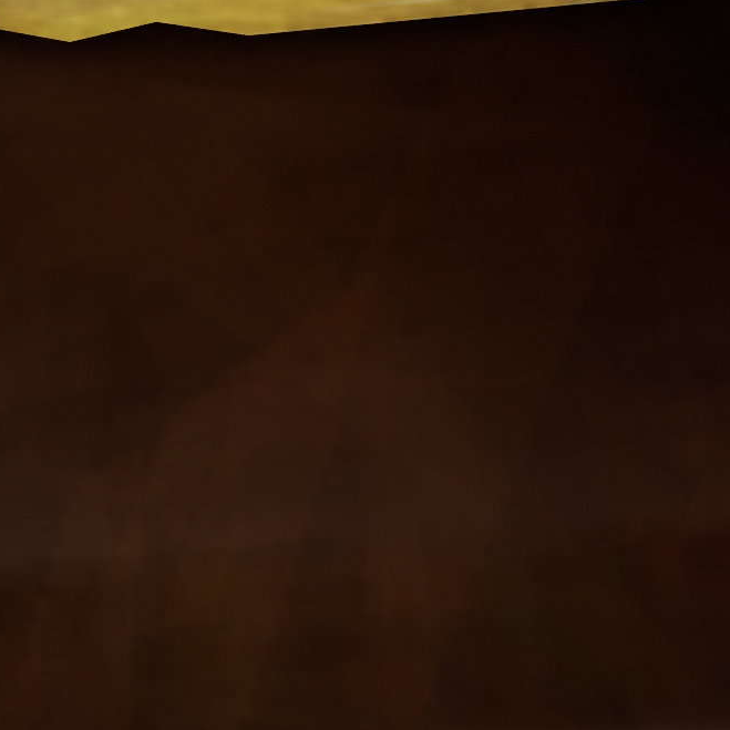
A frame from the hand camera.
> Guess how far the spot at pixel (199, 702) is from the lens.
about 14.5 centimeters
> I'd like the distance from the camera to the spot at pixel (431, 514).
about 15.5 centimeters
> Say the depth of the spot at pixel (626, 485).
about 15.6 centimeters
